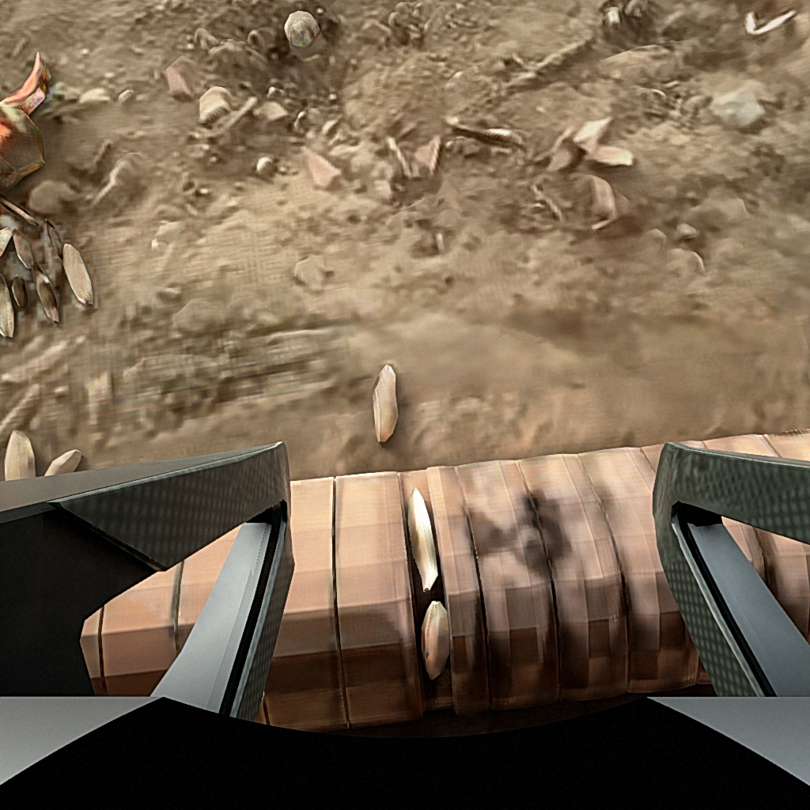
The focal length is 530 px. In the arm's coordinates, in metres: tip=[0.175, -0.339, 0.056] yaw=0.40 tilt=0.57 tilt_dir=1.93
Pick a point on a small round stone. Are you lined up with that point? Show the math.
Small round stone: pixel (305, 31)
Going straight down, the gripper lands at: (438, 492)
Error right in the image ≈ -0.050 m
Error up in the image ≈ 0.188 m
Image right, in the arm's axes = (cos(yaw), sin(yaw)) = (cos(0.40), sin(0.40)) = (0.921, 0.389)
Image up, in the arm's axes = (-sin(yaw), cos(yaw)) = (-0.389, 0.921)
Move = error right · image right + error up · image up = -0.050 · (0.921, 0.389) + 0.188 · (-0.389, 0.921) = (-0.119, 0.154) m
Target = tip + move = (0.175, -0.339) + (-0.119, 0.154) = (0.056, -0.185) m
Distance to move = √((-0.119)² + 0.154²) = 0.195 m
Lined up (within 0.02 m)? 0.195 ≥ 0.02, so no
